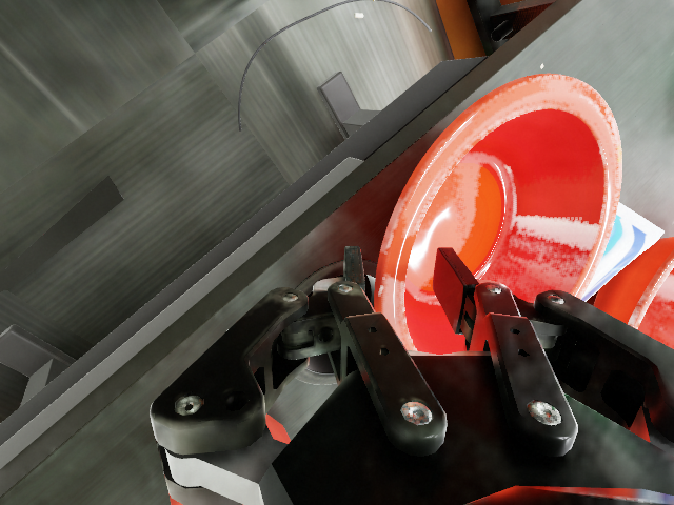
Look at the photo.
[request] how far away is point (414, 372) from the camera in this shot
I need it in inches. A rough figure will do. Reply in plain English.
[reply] In this image, the depth of point (414, 372) is roughly 3 inches.
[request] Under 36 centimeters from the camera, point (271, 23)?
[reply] No.
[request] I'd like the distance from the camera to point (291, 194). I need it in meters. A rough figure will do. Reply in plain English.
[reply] Point (291, 194) has a depth from the camera of 0.27 meters.
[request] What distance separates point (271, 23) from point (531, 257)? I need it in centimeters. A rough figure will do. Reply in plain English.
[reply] The direct distance between point (271, 23) and point (531, 257) works out to 79 centimeters.
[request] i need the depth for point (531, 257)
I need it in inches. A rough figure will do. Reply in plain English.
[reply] The range from the camera to point (531, 257) is 10 inches.
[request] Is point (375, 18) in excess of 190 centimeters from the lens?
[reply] No.
